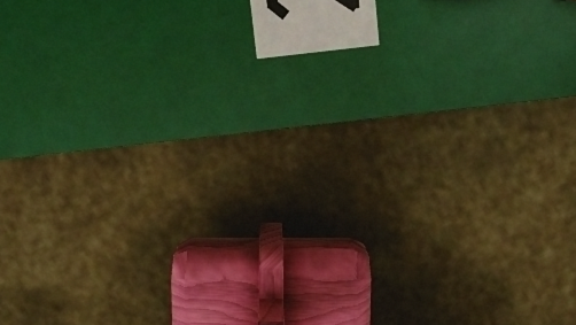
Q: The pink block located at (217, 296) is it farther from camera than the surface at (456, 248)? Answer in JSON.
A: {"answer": false}
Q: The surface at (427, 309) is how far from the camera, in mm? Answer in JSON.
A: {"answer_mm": 268}
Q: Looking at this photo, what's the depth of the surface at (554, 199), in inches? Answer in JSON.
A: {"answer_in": 10.1}
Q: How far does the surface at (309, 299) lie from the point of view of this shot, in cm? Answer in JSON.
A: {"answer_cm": 19.9}
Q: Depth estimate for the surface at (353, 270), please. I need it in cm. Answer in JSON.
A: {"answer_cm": 19.9}
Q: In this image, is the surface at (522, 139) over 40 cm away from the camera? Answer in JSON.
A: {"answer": false}
